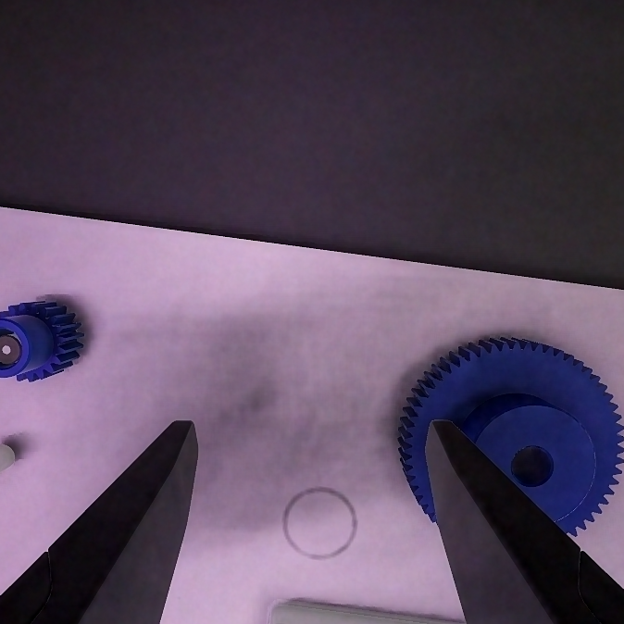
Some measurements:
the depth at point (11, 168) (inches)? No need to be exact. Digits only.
5
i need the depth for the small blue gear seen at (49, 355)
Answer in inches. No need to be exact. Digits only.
5
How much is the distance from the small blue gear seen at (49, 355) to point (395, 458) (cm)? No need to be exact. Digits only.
11
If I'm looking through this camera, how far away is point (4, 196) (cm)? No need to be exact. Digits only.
14
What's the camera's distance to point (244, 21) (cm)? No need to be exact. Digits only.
13
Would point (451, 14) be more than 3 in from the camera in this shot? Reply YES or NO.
YES
